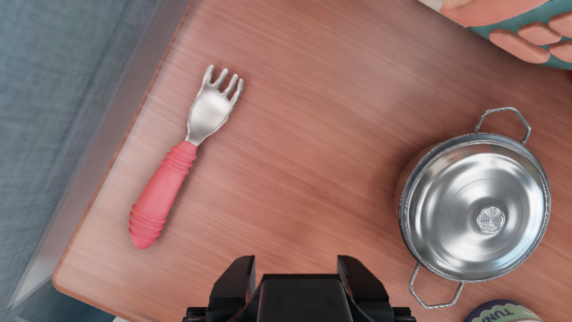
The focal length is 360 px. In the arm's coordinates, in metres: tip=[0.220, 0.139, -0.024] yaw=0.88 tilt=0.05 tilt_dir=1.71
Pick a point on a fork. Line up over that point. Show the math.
Fork: at (153, 202)
Going straight down, the gripper lands at: (290, 232)
Gap right in the picture: about -0.092 m
Gap up in the picture: about 0.029 m
Picture right, in the arm's axes = (cos(yaw), sin(yaw)) = (cos(0.88), sin(0.88)) = (0.637, 0.771)
Picture up, in the arm's axes = (-sin(yaw), cos(yaw)) = (-0.771, 0.637)
Move = gap right * picture right + gap up * picture up = -0.092 * (0.637, 0.771) + 0.029 * (-0.771, 0.637) = (-0.081, -0.052) m
Goal = tip + move = (0.220, 0.139) + (-0.081, -0.052) = (0.139, 0.087) m
Distance to move = sqrt((-0.081)^2 + (-0.052)^2) = 0.096 m
Lined up already (within 0.02 m)? 0.096 >= 0.02, so no
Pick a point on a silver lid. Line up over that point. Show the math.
Silver lid: at (494, 197)
Going straight down, the gripper lands at: (290, 232)
Gap right in the picture: about 0.122 m
Gap up in the picture: about 0.037 m
Picture right, in the arm's axes = (cos(yaw), sin(yaw)) = (cos(0.88), sin(0.88)) = (0.637, 0.771)
Picture up, in the arm's axes = (-sin(yaw), cos(yaw)) = (-0.771, 0.637)
Move = gap right * picture right + gap up * picture up = 0.122 * (0.637, 0.771) + 0.037 * (-0.771, 0.637) = (0.049, 0.118) m
Goal = tip + move = (0.220, 0.139) + (0.049, 0.118) = (0.269, 0.257) m
Distance to move = sqrt(0.049^2 + 0.118^2) = 0.128 m
Lined up already (within 0.02 m)? 0.128 >= 0.02, so no
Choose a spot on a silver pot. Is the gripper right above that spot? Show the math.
Silver pot: at (437, 148)
Going straight down, the gripper lands at: (290, 232)
Gap right in the picture: about 0.090 m
Gap up in the picture: about 0.065 m
Picture right, in the arm's axes = (cos(yaw), sin(yaw)) = (cos(0.88), sin(0.88)) = (0.637, 0.771)
Picture up, in the arm's axes = (-sin(yaw), cos(yaw)) = (-0.771, 0.637)
Move = gap right * picture right + gap up * picture up = 0.090 * (0.637, 0.771) + 0.065 * (-0.771, 0.637) = (0.007, 0.111) m
Goal = tip + move = (0.220, 0.139) + (0.007, 0.111) = (0.227, 0.250) m
Distance to move = sqrt(0.007^2 + 0.111^2) = 0.111 m
Lined up (within 0.02 m)? 0.111 >= 0.02, so no
